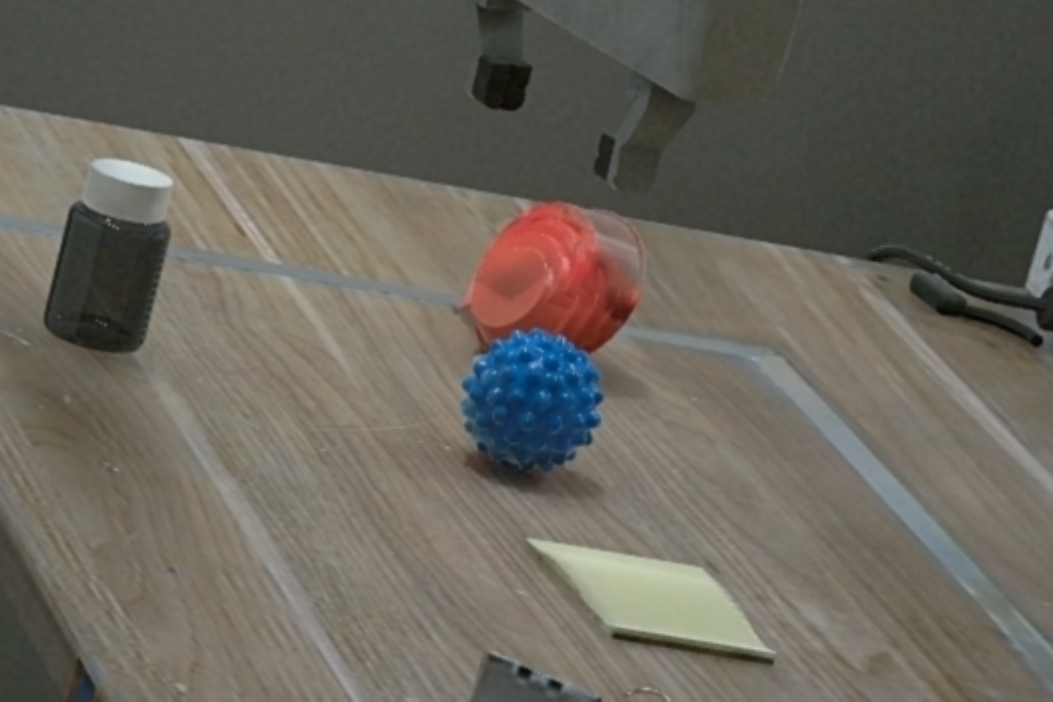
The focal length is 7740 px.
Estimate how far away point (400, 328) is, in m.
3.578
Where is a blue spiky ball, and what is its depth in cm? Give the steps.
Location: (525, 377)
Endpoints: (521, 470), (541, 330)
Apparent size = √((541 − 521)² + (470 − 330)²) = 141 px
Physical size ≈ 6.2 cm
Distance = focal length × physical size ÷ apparent size = 7740 × 6.2 ÷ 141 = 340.3 cm
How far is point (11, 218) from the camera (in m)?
3.604
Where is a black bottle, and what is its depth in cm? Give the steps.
Location: (101, 316)
Endpoints: (89, 349), (120, 219)
Apparent size = √((120 − 89)² + (349 − 219)²) = 134 px
Physical size ≈ 6.0 cm
Distance = focal length × physical size ÷ apparent size = 7740 × 6.0 ÷ 134 = 346.6 cm
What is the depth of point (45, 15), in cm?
502.4
